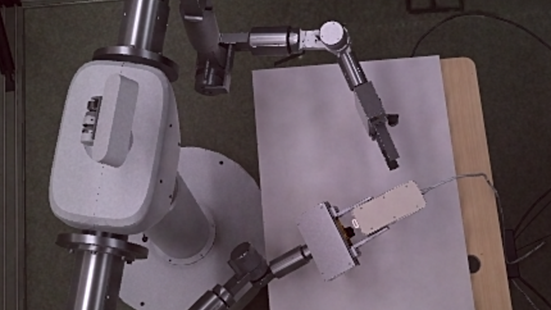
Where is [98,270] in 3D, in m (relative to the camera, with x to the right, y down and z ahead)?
(-0.328, 0.215, 1.765)

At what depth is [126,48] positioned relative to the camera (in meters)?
1.827

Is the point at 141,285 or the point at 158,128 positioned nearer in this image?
the point at 158,128

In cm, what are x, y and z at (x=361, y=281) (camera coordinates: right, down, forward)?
(21.2, 31.0, 233.2)

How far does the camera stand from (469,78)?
2.468 m

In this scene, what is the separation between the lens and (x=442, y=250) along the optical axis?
234.2 cm

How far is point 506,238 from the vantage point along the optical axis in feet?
9.671

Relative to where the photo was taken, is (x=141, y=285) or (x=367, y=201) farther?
(x=141, y=285)

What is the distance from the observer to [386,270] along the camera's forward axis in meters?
2.335

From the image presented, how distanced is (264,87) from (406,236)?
52.9 cm

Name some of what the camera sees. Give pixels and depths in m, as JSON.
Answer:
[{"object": "white power strip", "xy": [404, 205], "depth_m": 2.162}]

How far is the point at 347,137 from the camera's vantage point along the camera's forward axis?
2.423m

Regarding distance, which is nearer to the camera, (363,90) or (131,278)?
(363,90)

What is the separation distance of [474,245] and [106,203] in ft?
3.370

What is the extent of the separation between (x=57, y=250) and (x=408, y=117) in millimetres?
1263

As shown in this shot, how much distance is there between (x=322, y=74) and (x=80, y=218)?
93.4 cm

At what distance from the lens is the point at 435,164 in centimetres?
239.6

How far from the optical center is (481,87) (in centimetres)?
310.6
